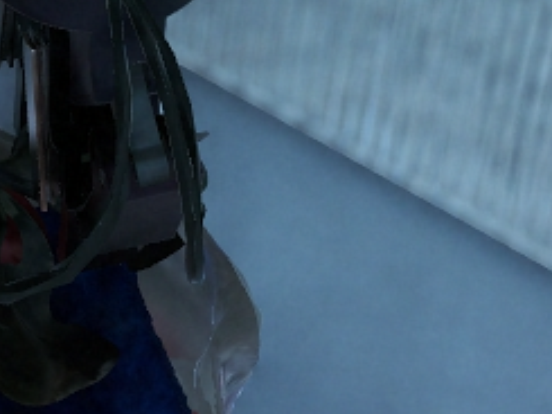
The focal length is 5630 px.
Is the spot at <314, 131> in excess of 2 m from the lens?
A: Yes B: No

B

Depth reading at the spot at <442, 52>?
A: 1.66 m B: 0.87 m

A

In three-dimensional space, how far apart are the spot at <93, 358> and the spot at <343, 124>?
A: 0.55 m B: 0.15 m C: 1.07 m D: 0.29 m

B

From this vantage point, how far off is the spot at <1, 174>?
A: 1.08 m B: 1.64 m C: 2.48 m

B

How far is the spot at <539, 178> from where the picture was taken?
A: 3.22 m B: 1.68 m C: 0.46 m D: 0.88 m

B

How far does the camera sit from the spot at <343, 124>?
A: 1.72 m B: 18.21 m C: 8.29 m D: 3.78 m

A

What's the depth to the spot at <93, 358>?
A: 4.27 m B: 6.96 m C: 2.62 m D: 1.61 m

D

